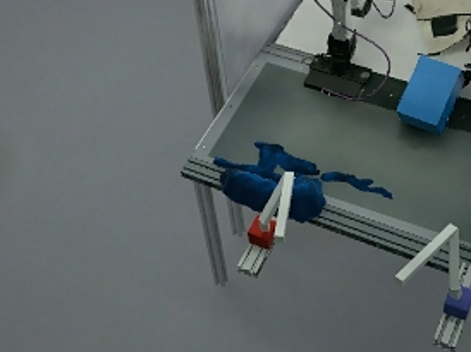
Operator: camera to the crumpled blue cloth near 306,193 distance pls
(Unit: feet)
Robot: It's roughly 8.5 ft from the lens.
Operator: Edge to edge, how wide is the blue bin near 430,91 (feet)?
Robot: roughly 0.5 ft
